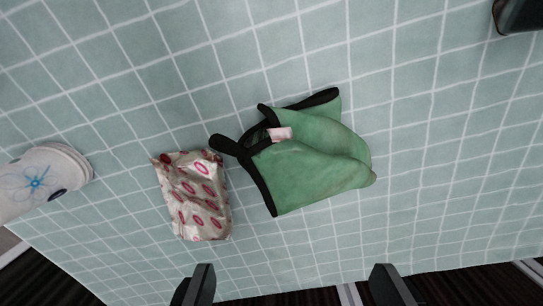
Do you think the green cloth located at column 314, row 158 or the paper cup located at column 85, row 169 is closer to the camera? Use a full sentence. When the green cloth located at column 314, row 158 and the paper cup located at column 85, row 169 are compared by distance to the camera, the closer is the green cloth.
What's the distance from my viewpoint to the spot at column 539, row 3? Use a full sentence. The camera sees the spot at column 539, row 3 at a depth of 147 millimeters.
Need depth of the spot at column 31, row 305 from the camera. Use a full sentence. In this image, the depth of the spot at column 31, row 305 is roughly 450 millimeters.
